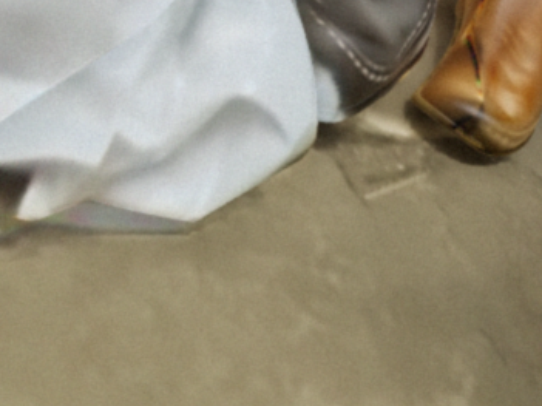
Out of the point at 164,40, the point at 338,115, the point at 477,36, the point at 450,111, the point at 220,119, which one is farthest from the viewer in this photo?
the point at 477,36

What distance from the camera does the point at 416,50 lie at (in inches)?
12.27

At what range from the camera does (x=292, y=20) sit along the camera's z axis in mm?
227

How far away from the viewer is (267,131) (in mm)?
222

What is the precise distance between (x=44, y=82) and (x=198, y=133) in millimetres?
75

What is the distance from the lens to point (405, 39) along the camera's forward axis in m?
0.295

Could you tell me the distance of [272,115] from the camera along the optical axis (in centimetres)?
21.9

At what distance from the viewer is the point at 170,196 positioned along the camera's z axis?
0.697 feet

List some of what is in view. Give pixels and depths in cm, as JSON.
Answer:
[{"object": "tan slip-on shoe", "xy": [508, 84], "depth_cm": 36.8}]

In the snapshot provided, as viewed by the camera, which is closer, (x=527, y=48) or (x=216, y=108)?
(x=216, y=108)

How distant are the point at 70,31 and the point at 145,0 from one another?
0.093 ft

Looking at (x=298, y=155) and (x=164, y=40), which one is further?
(x=298, y=155)

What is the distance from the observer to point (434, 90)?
1.125 feet

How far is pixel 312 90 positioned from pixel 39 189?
125mm

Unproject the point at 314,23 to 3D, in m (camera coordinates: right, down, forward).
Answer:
(0.021, -0.085, 0.255)

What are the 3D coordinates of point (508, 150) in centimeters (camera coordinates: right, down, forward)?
(16.1, -3.6, 35.3)

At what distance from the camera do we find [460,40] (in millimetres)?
378

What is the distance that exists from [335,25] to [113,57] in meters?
0.126
